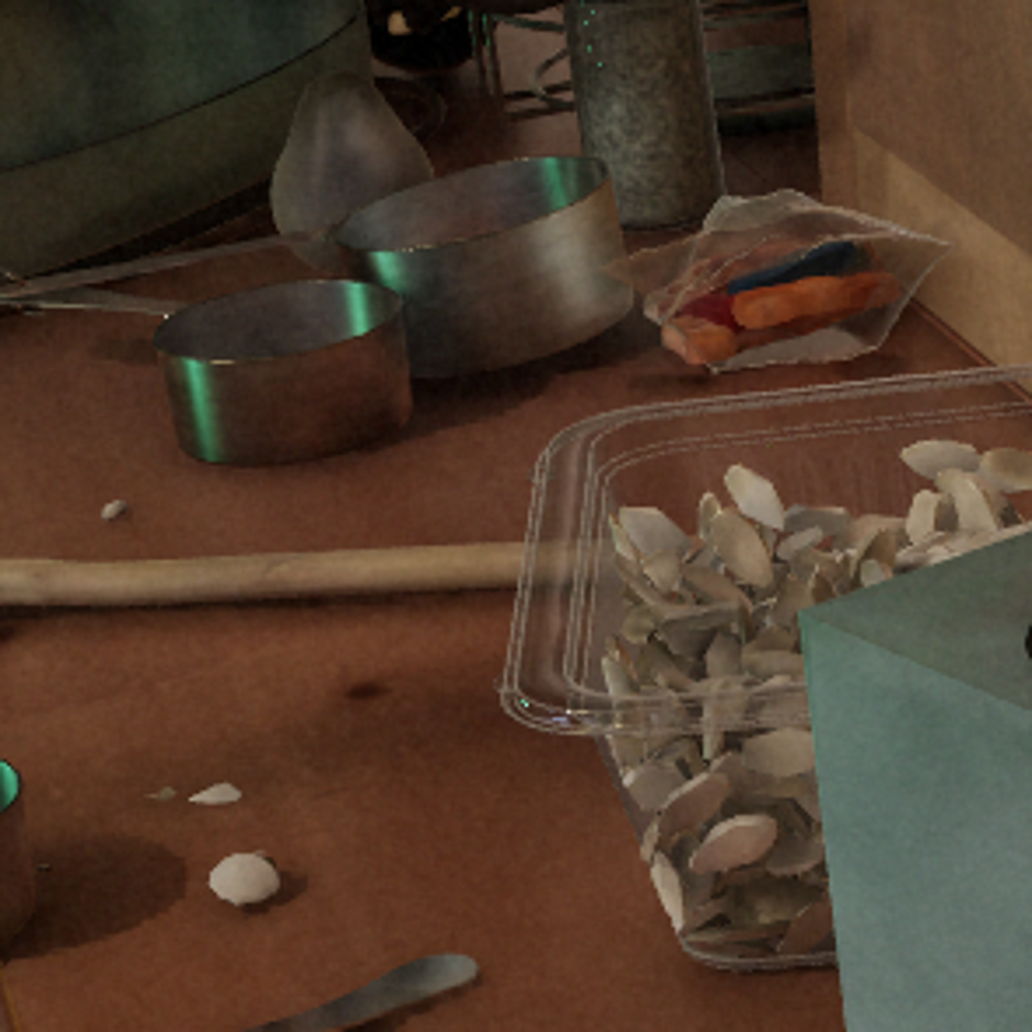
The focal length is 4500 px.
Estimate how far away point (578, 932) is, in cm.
92.2
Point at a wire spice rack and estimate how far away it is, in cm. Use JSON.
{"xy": [760, 82], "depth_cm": 153.9}
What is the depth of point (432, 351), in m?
1.285
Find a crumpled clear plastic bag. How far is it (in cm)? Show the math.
Position in the image: (757, 288)
Edge pixels: (636, 290), (933, 264)
Span in the image = √((933 - 636)² + (290 - 264)²) = 298 px
Physical span ≈ 8.3 cm
Distance from the camera = focal length · physical span / span in the image = 4500 · 8.3 / 298 = 125.3 cm
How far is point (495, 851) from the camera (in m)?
0.969
